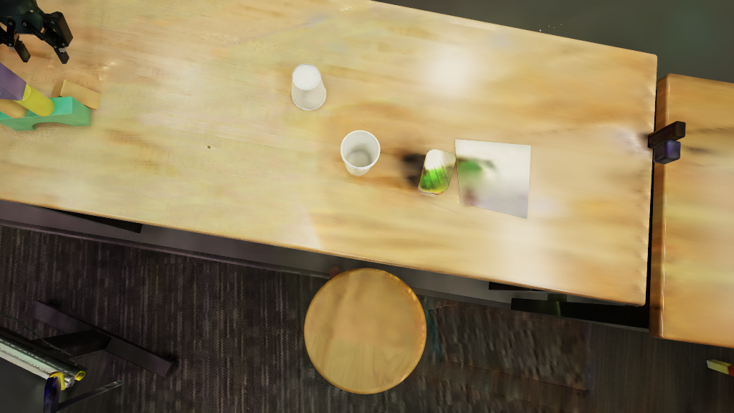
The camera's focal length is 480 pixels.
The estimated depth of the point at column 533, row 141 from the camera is 1075mm.
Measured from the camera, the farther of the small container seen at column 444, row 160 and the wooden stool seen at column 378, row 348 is the wooden stool.
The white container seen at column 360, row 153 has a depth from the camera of 1028mm.
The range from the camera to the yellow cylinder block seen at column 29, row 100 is 877mm.
